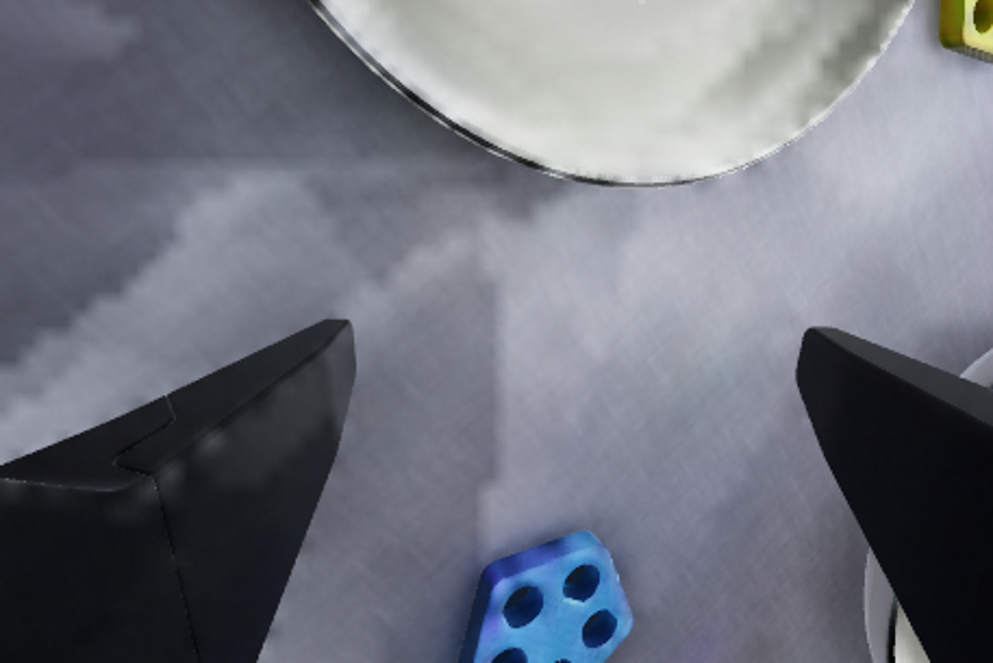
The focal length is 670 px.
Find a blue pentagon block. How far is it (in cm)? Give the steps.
Pixel: (518, 627)
Endpoints: (458, 660), (627, 600)
Size in pixels = sqrt((627 - 458)^2 + (660 - 600)^2) = 179 px
Actual size: about 5.1 cm
Distance = focal length * actual size / size in pixels = 670 * 5.1 / 179 = 19.1 cm
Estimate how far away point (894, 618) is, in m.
0.217
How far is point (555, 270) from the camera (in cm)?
17.1
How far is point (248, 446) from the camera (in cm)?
7.3
